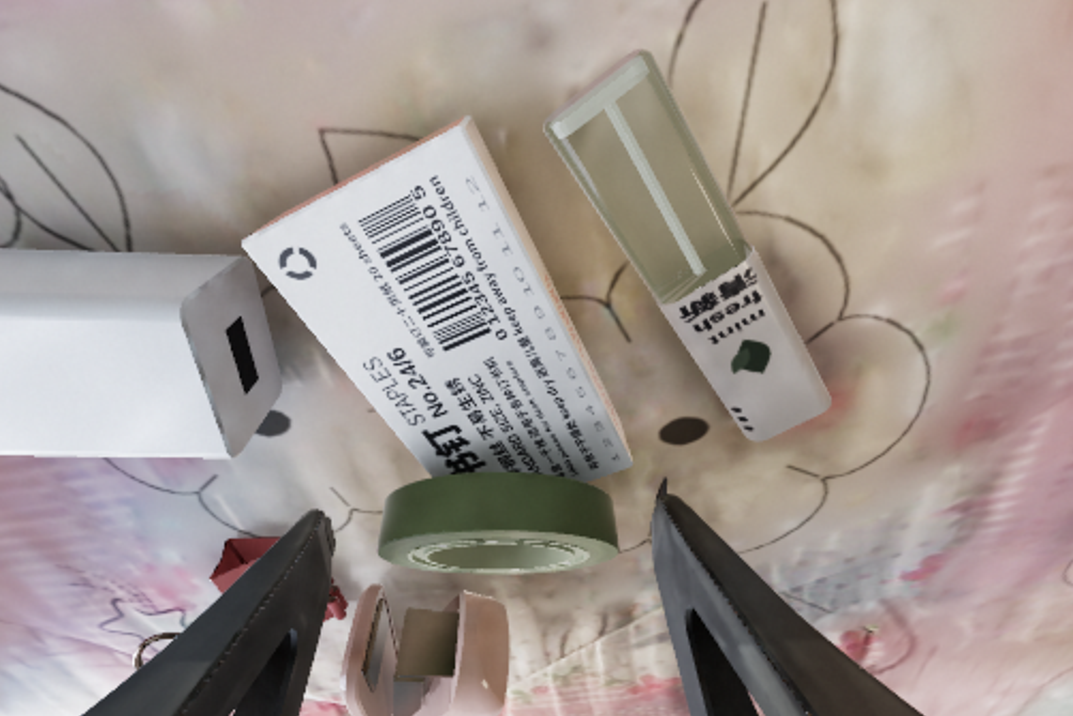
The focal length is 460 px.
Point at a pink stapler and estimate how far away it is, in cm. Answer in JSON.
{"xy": [447, 663], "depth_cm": 11.4}
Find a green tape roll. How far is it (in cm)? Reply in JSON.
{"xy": [452, 507], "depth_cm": 7.7}
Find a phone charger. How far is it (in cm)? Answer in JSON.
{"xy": [107, 368], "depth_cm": 6.7}
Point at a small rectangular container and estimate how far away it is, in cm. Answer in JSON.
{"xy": [740, 351], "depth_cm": 8.2}
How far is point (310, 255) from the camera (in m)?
0.067
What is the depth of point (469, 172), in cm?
6.1
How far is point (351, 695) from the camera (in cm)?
10.4
